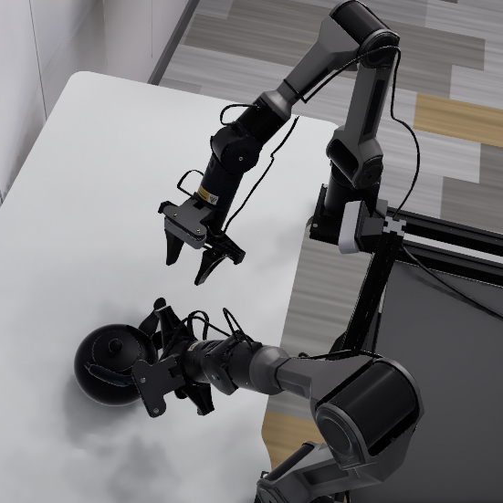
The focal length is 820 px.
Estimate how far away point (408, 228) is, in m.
1.579
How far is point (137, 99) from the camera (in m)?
1.755
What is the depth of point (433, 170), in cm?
276.0
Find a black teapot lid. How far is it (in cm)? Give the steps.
Pixel: (120, 353)
Endpoints: (92, 351), (139, 351)
Apparent size = 139 − 92 = 47 px
Real size ≈ 7.3 cm
Distance from the camera = focal length × real size / apparent size = 820 × 7.3 / 47 = 127.4 cm
